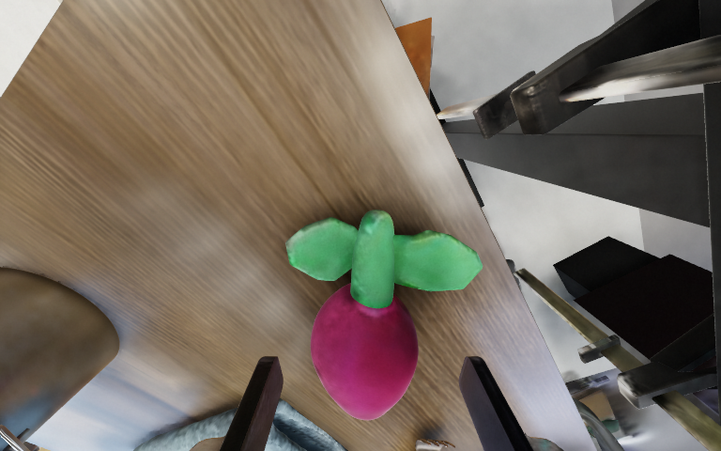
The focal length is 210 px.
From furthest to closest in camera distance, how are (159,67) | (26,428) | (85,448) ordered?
(85,448) > (26,428) > (159,67)

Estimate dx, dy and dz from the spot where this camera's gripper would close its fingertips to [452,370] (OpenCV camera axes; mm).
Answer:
(64, 46, 46)

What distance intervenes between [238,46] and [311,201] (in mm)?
64

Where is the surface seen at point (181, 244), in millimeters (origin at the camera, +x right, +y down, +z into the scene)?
(-96, 10, 113)

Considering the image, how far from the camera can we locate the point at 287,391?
6.59 inches

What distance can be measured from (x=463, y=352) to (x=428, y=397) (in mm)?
57

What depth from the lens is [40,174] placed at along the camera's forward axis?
9.8cm

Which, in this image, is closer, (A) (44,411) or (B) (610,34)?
(B) (610,34)

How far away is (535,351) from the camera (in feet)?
0.482

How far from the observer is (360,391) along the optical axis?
0.293 feet

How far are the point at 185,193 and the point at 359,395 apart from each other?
0.400 feet

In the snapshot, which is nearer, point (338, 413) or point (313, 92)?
point (313, 92)

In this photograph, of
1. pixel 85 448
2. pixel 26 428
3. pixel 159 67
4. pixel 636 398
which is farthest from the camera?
pixel 85 448

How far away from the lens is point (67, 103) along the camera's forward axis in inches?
3.41

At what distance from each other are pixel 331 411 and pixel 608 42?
0.278m

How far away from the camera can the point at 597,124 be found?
0.210 m

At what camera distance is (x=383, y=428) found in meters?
0.190

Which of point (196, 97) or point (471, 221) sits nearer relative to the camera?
point (196, 97)

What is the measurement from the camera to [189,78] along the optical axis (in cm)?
8.3

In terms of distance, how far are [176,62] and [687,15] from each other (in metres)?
0.197

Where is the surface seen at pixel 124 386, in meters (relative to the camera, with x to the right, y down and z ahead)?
(-0.185, 0.126, 0.166)

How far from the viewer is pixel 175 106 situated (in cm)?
8.7

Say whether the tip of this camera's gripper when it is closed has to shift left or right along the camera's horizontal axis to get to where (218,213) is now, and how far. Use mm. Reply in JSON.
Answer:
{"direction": "left", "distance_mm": 75}

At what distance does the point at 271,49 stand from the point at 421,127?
6.4 cm

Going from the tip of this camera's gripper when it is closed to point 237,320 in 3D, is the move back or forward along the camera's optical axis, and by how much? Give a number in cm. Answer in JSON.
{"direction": "forward", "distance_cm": 2.7}

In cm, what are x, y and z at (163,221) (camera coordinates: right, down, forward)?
(-10.0, -0.2, 10.8)

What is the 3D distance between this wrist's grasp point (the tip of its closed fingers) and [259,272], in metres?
0.071
